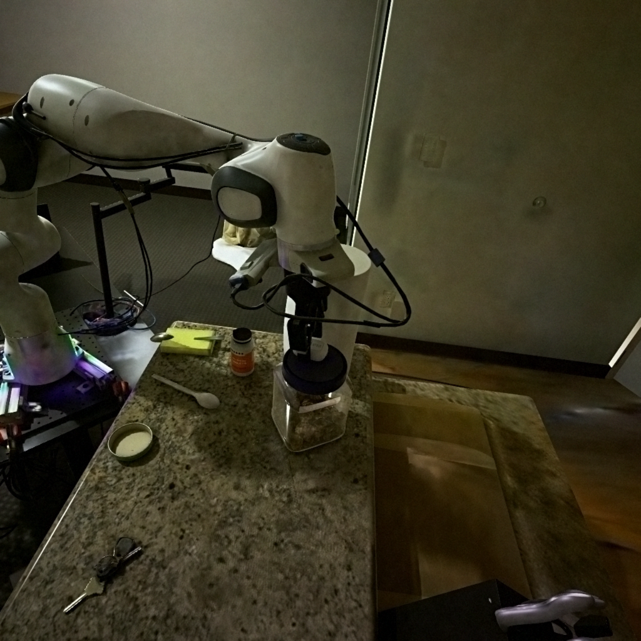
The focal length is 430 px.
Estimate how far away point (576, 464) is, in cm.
203.9
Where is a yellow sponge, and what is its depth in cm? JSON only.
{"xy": [183, 340], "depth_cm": 98.7}
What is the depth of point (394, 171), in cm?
195.0
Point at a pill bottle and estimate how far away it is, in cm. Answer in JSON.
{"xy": [239, 365], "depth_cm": 91.8}
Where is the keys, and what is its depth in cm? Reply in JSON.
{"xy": [123, 544], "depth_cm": 63.3}
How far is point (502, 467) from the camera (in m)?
0.953
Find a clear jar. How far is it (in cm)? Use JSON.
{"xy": [311, 419], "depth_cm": 74.6}
